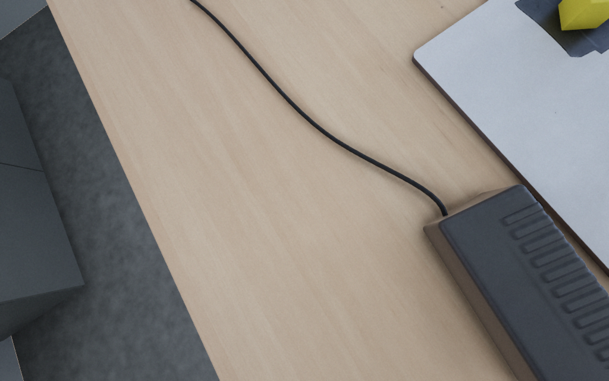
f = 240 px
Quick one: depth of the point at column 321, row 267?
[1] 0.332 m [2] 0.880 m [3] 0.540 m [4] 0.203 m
[4]

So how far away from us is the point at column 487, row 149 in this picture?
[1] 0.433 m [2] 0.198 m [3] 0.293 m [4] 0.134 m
[2]

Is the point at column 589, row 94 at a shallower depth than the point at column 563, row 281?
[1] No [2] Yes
[1]

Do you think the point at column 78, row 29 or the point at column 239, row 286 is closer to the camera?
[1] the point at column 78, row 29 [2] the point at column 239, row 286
[2]

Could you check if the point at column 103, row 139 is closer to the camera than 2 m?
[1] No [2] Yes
[2]

